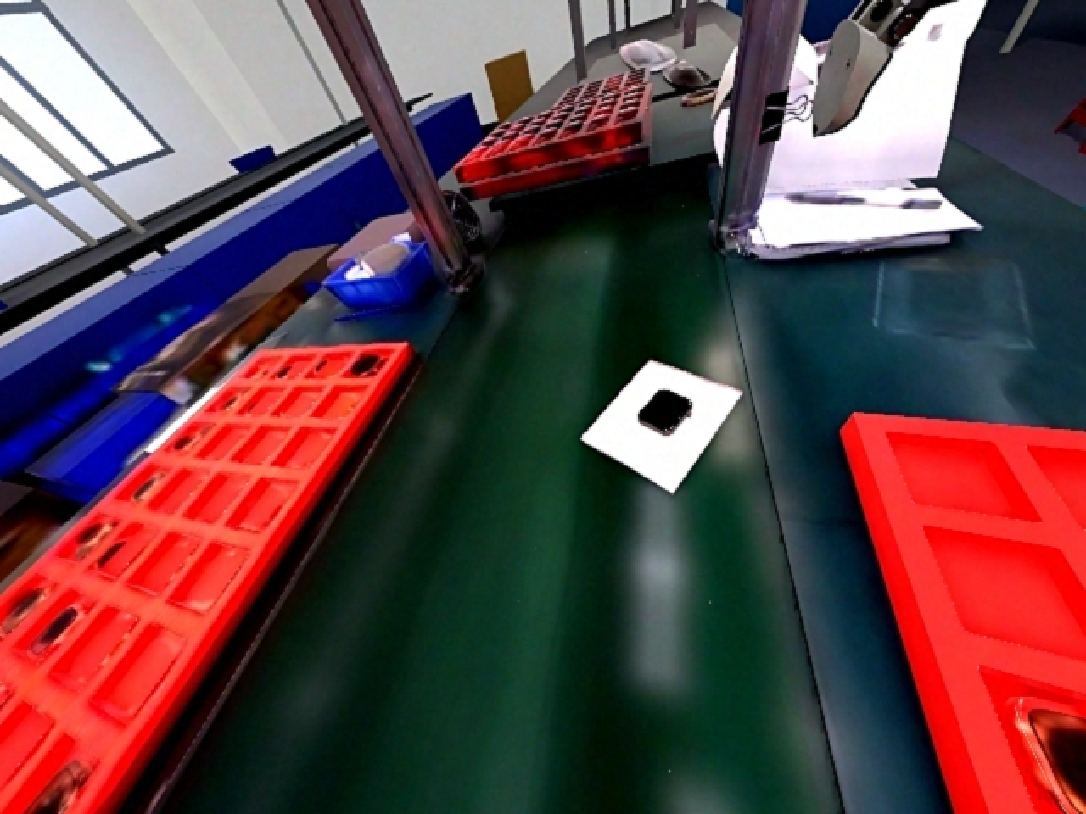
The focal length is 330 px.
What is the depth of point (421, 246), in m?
0.575
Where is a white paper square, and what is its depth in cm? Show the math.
Pixel: (640, 441)
Edges: (623, 390), (705, 446)
Apparent size = √((705 - 623)² + (446 - 390)²) = 99 px
Physical size ≈ 9.3 cm
Distance from the camera = focal length × physical size / apparent size = 330 × 9.3 / 99 = 31.0 cm
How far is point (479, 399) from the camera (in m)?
0.379
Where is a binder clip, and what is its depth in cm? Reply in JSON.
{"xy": [772, 133], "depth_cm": 34.7}
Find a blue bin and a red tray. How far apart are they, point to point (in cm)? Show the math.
Blue bin: at (348, 282), depth ≈ 55.6 cm
Red tray: at (540, 138), depth ≈ 67.2 cm
Difference in the image plane ≈ 46.9 cm
Depth difference = 67.2 - 55.6 = 11.6 cm
Distance = √(difference in the image plane² + depth difference²) = √(46.9² + 11.6²) = 48.3 cm
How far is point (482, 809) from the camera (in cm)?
17.6
